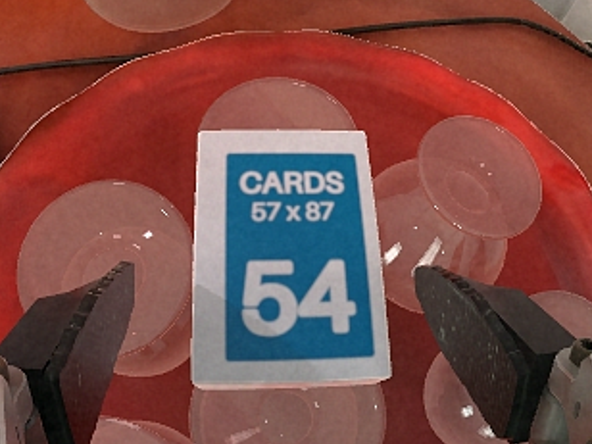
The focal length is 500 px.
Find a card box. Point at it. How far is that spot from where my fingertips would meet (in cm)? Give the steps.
Where the fingertips would meet: at (275, 271), depth ≈ 13.5 cm
Card box: at (254, 298), depth ≈ 13.3 cm
Ahead = object depth - fingertip depth = 13.3 - 13.5 = -0.2 cm
Right of the fingertips ≈ -0.6 cm
Down from the fingertips ≈ 0.7 cm
Total distance = √(ahead² + right² + down²) = √((-0.2)² + (-0.6)² + 0.7²) = 0.9 cm
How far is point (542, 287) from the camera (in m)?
0.252
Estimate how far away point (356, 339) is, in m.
0.130
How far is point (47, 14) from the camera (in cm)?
31.8
